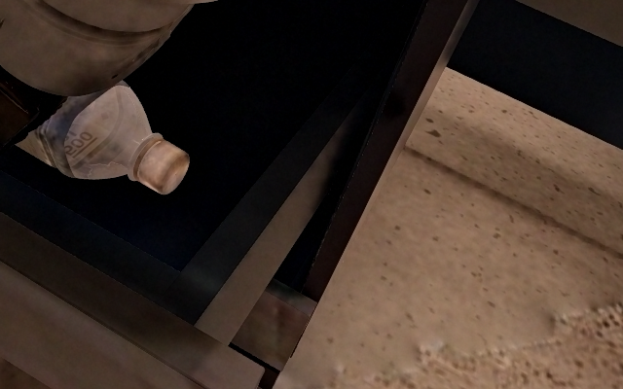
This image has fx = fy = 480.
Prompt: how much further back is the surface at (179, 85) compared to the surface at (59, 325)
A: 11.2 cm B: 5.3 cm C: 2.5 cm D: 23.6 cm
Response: D

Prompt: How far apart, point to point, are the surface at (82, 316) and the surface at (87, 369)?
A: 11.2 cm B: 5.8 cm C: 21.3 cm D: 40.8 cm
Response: B

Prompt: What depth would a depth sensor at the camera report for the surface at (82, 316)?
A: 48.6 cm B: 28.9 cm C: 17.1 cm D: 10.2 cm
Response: C

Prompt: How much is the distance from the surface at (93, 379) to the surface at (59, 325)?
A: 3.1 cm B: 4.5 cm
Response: B

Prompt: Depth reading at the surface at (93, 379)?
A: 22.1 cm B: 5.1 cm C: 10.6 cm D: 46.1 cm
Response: A

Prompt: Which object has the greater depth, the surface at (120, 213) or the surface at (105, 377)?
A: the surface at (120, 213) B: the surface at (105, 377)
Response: A

